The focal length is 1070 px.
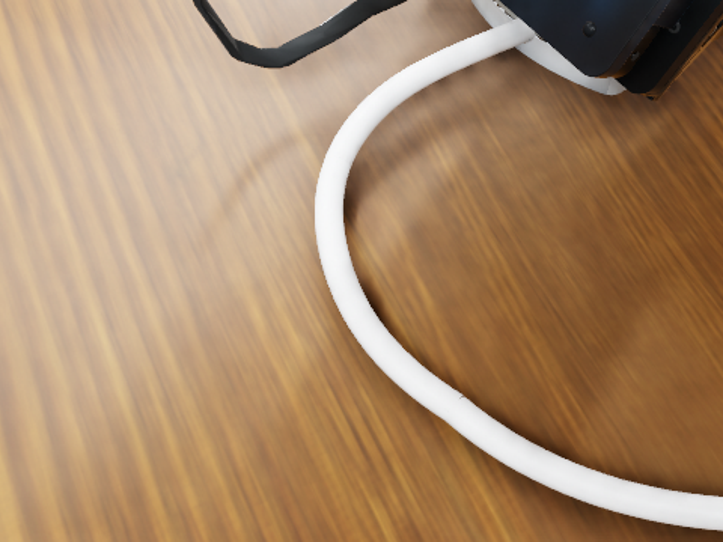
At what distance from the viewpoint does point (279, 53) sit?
0.321 meters

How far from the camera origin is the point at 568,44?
11.57 inches

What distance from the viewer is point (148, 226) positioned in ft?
1.008

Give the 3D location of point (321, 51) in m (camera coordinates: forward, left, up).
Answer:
(0.351, 0.013, 0.072)

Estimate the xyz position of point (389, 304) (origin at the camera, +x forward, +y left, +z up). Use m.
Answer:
(0.296, -0.008, -0.009)

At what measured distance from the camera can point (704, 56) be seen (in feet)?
1.177

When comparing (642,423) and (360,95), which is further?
(360,95)

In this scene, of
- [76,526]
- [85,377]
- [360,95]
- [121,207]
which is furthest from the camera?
[360,95]

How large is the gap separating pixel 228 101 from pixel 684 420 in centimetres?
16.6

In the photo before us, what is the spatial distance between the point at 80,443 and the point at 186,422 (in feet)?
0.087

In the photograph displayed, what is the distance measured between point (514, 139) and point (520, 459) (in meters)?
0.112

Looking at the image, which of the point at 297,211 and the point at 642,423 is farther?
the point at 297,211

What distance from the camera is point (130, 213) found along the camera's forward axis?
0.310 metres

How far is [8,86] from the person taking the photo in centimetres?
33.6

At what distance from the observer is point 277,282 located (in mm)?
299

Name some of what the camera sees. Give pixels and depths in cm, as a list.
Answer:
- white power cord (702, 517): 25.6 cm

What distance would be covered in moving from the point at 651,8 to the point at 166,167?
5.68 inches

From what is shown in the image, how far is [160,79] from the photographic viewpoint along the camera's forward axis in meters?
0.341
